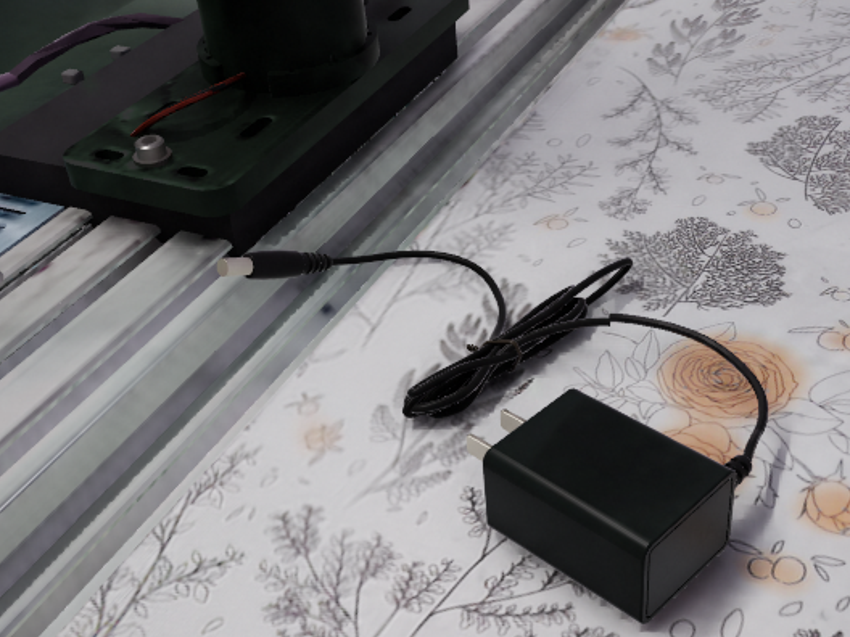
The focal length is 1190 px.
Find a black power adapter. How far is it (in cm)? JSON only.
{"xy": [620, 510], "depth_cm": 26.2}
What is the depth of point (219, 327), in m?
0.38
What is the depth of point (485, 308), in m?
0.38
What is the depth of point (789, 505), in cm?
29.8
